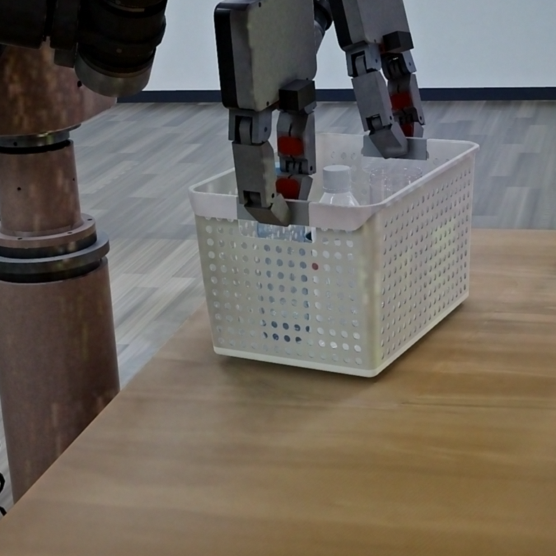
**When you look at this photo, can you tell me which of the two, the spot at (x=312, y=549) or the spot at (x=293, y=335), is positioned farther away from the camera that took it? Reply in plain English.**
The spot at (x=293, y=335) is farther.

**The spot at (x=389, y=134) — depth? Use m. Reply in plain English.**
Its depth is about 1.71 metres.

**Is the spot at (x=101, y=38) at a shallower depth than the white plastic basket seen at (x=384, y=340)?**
yes

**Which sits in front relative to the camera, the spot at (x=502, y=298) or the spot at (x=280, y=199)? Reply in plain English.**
The spot at (x=280, y=199) is in front.

